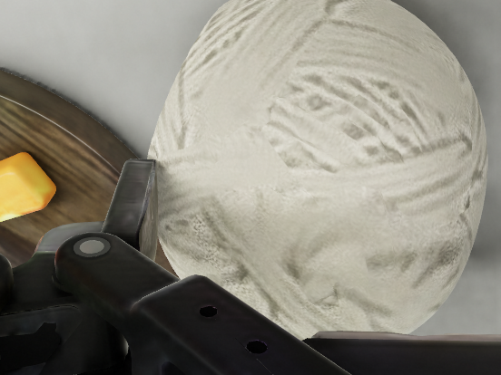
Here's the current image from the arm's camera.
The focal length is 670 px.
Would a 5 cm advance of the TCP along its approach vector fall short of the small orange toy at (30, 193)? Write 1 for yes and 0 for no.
0
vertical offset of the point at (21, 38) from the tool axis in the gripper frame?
up by 2.4 cm
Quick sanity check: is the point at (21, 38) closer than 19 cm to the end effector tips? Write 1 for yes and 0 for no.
1
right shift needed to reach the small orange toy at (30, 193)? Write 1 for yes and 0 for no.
0
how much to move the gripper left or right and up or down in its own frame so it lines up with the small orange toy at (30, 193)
left by 8.3 cm; down by 1.6 cm
